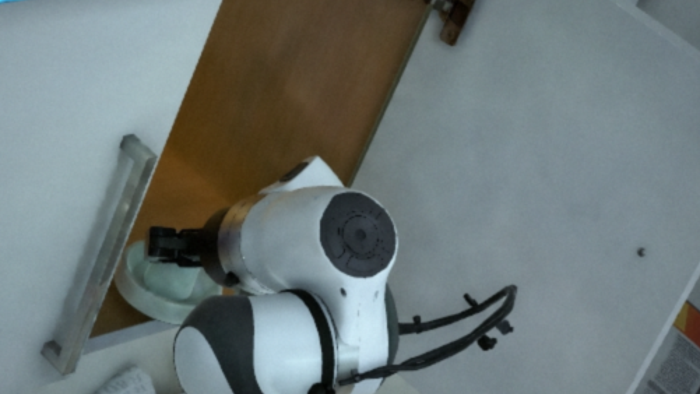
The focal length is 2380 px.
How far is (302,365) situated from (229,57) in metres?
0.570

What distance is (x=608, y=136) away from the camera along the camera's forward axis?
2.121 metres

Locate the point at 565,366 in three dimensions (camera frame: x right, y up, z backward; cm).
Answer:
(19.9, -15.7, -220.7)

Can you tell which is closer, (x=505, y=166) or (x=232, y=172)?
(x=505, y=166)

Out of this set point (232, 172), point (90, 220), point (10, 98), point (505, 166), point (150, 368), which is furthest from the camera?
point (150, 368)

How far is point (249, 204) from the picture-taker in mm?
2008

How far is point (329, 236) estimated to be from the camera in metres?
1.882

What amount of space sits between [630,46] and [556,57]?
7.7cm

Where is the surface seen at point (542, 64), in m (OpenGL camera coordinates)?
(0.173, 0.119, -2.145)

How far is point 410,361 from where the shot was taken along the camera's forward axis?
1.933 meters

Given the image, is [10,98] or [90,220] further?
[90,220]

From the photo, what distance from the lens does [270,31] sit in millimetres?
2347

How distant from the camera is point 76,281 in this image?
2.039 meters

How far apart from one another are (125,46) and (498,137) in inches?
17.66

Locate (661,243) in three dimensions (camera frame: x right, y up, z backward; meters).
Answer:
(0.276, -0.041, -2.115)

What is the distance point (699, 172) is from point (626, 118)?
8.2 centimetres

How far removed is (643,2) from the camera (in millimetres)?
2473

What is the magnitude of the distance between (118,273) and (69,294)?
157mm

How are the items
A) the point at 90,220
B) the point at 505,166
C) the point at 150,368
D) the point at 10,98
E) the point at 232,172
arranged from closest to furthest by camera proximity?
the point at 10,98 → the point at 90,220 → the point at 505,166 → the point at 232,172 → the point at 150,368

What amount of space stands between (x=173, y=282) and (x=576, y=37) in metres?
0.431

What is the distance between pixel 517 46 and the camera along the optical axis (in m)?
2.156

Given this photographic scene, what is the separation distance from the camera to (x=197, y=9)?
191.4 centimetres

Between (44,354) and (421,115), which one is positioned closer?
(44,354)
